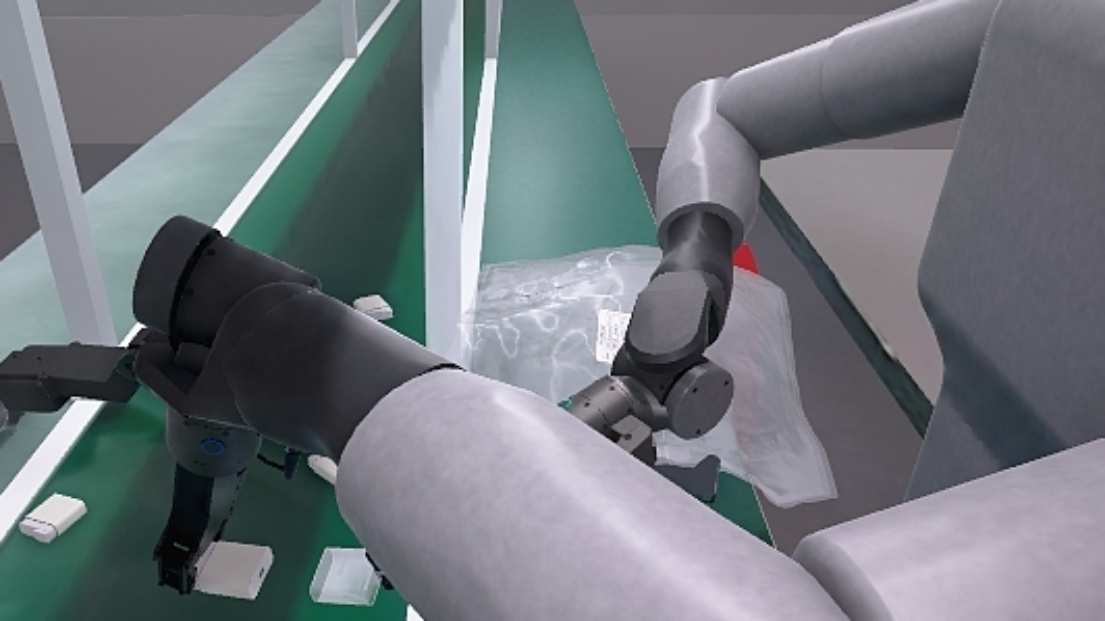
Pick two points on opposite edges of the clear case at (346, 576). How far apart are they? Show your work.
True size ~ 4.1 cm
Endpoints: (345, 603), (348, 548)
Size in pixels = sqrt((348 - 345)**2 + (603 - 548)**2) = 55 px
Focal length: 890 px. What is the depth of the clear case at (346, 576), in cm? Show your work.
Distance = focal length * true size / size in pixels = 890 * 4.1 / 55 = 66.3 cm
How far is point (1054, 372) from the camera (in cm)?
41.4
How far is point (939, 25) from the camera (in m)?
0.612
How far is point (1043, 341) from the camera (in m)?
0.423
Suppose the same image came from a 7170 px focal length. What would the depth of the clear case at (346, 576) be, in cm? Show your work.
Distance = focal length * true size / size in pixels = 7170 * 4.1 / 55 = 534.5 cm
